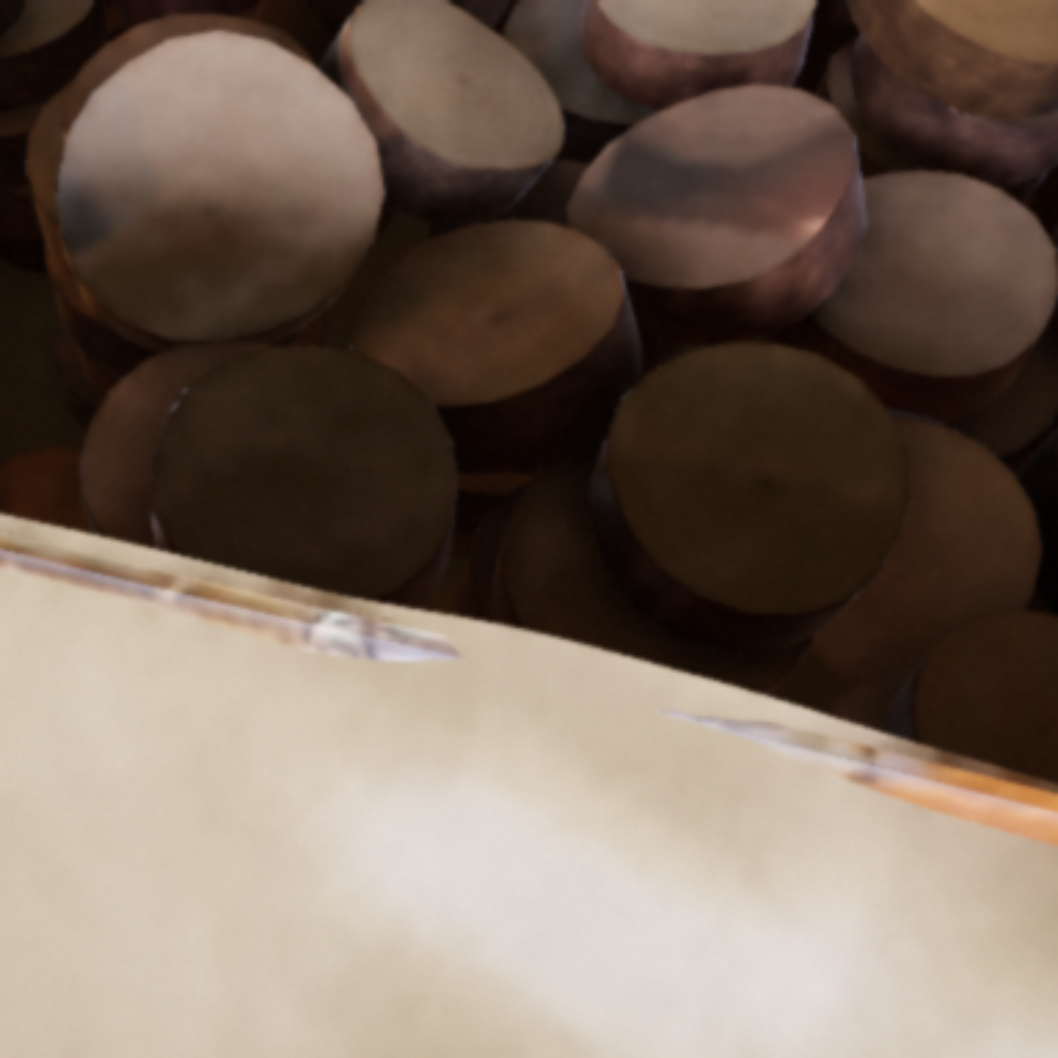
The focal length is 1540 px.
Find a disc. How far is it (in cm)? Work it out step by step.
Pixel: (745, 511)
Edges: (699, 644), (797, 350)
Apparent size = √((797 − 699)² + (644 − 350)²) = 310 px
Actual size ≈ 6.0 cm
Depth = focal length × actual size / apparent size = 1540 × 6.0 / 310 = 29.8 cm
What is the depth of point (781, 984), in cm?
18.8
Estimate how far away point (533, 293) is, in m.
0.309
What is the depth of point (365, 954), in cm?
19.5
